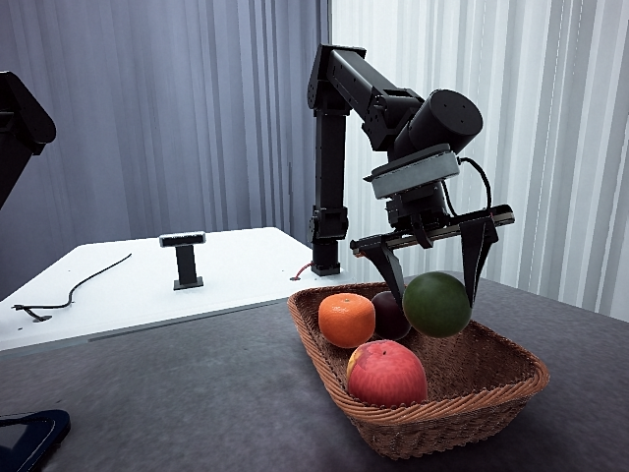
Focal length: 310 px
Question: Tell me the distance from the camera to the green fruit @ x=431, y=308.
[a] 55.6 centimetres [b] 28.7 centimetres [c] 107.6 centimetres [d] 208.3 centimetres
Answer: [b]

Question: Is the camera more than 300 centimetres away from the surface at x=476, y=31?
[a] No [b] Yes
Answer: [a]

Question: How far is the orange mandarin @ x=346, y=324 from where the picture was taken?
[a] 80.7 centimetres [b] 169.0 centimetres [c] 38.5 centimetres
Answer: [c]

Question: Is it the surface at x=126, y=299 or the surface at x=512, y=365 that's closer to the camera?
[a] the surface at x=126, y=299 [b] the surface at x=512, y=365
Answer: [b]

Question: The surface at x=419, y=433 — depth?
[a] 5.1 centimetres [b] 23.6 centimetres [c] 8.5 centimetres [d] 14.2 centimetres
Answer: [b]

